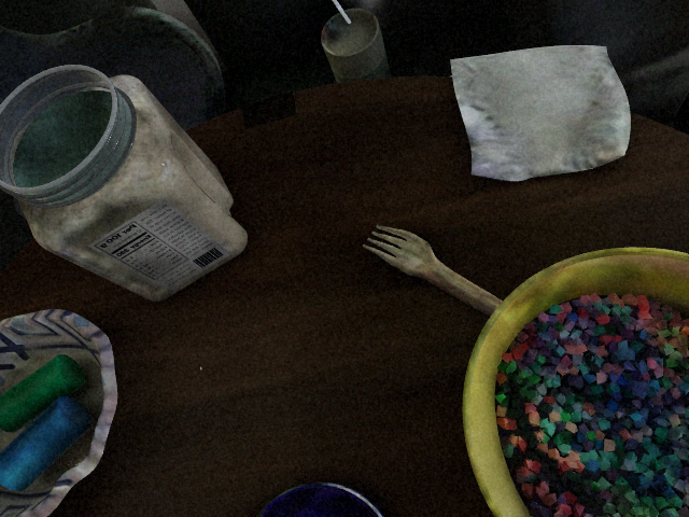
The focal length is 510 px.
The estimated depth of the white sheet at [548, 114] from the camera is 0.38 m.
Comparing how far the yellow bowl at [550, 285] and the blue cylinder block at [50, 443] are from the camera, the farther is the blue cylinder block.
The large jar at [122, 225] and the fork at [416, 250] sit about 0.19 m from each other.
The fork at [416, 250] has a depth from the camera of 0.36 m.
The estimated depth of the large jar at [122, 225] from the camera is 0.30 m.
The distance from the camera to the spot at [576, 18] is 0.80 m.
From the lens, the spot at [150, 443] is about 0.36 m away.
The spot at [250, 210] lies at roughly 0.41 m from the camera.
